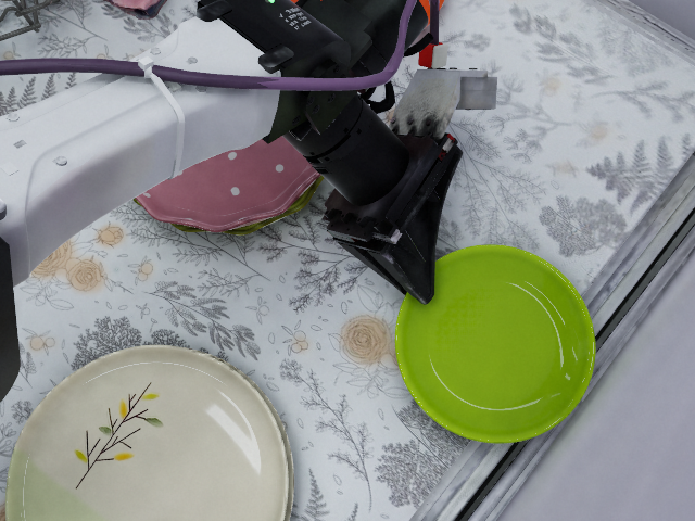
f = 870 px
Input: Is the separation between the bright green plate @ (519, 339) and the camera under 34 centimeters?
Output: no
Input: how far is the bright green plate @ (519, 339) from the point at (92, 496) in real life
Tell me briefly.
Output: About 34.4 centimeters.
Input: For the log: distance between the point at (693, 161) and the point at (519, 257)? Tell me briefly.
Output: Close to 18.7 centimeters.
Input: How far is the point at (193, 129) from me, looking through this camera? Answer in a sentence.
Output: I'd estimate 44.2 centimeters.
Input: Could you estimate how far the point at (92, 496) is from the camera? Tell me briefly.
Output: 64.6 centimeters from the camera.
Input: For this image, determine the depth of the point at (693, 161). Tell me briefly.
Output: Close to 73.3 centimeters.
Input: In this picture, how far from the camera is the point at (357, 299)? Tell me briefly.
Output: Somewhere near 69.9 centimeters.
